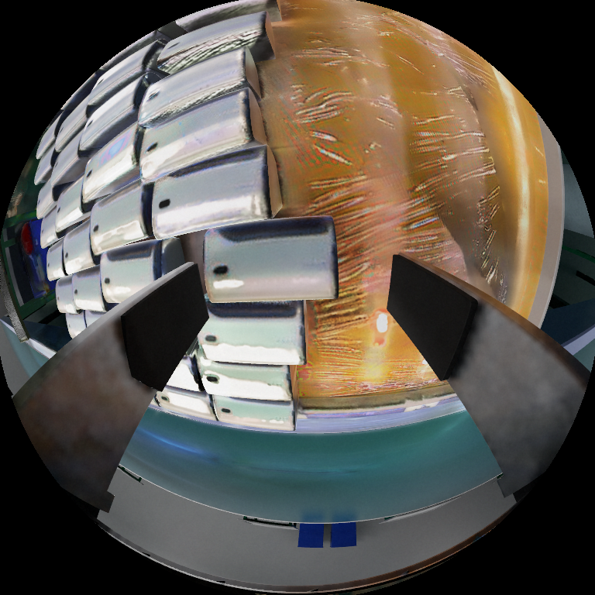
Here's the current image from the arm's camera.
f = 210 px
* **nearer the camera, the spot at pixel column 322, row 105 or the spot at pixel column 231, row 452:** the spot at pixel column 322, row 105
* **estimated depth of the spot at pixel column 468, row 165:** 9cm
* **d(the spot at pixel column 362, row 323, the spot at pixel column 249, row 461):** 33cm
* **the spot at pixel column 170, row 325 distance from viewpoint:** 6cm
